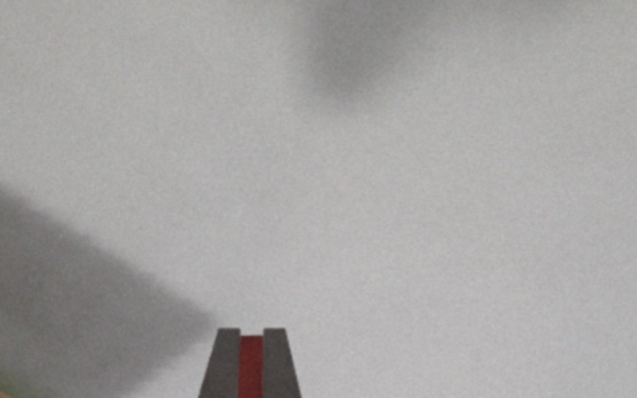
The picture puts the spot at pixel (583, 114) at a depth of 0.29 meters.
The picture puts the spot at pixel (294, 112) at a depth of 0.29 meters.
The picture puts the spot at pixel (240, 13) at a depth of 0.27 meters.
